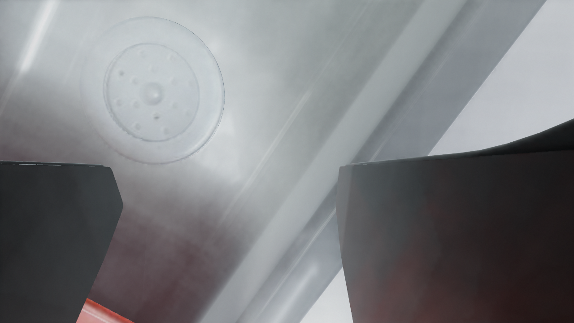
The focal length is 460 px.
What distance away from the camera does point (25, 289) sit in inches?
2.52

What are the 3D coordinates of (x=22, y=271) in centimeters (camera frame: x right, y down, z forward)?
(-3.6, 1.5, 6.3)

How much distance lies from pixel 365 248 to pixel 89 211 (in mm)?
49

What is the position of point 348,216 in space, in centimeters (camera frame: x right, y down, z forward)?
(1.1, 0.9, 7.9)

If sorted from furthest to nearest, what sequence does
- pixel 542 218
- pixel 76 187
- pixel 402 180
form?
pixel 76 187, pixel 402 180, pixel 542 218

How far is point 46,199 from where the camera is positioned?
6.8cm

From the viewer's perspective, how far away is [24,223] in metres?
0.063

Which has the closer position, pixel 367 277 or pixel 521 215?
pixel 521 215

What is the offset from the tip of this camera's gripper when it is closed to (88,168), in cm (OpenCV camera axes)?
(-2.3, -0.3, -1.4)

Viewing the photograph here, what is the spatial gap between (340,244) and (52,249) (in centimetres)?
5.0

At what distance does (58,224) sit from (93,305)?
71 mm

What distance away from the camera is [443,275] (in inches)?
1.45

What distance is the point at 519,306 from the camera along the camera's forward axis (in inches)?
1.01

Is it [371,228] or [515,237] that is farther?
[371,228]

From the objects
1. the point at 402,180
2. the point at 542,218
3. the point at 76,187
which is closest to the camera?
the point at 542,218

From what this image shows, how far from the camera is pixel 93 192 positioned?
3.30 inches

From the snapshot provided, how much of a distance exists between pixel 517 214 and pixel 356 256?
5.0 centimetres

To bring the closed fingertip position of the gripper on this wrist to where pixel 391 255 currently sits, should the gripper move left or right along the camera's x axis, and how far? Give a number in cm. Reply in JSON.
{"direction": "right", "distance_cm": 2.4}

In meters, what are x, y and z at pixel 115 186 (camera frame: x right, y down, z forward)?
(-0.035, 0.005, 0.094)

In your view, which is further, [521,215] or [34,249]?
[34,249]

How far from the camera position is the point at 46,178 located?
68 millimetres

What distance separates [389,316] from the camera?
54mm

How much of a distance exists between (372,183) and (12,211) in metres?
0.048

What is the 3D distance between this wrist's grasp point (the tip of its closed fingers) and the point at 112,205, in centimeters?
2.3

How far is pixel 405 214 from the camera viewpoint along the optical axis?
0.046 metres
